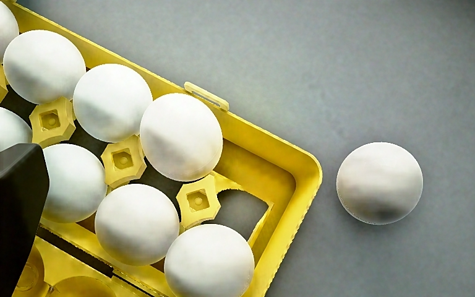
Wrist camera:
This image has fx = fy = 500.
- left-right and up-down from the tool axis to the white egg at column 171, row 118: 3.5 centimetres left, 4.9 centimetres down
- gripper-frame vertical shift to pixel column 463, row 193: 10.6 centimetres down
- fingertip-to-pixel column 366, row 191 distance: 13.9 centimetres
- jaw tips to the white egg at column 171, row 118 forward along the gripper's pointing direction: 11.5 centimetres
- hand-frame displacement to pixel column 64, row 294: 9.1 centimetres left, 13.4 centimetres down, 8.9 centimetres forward
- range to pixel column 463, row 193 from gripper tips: 21.0 centimetres
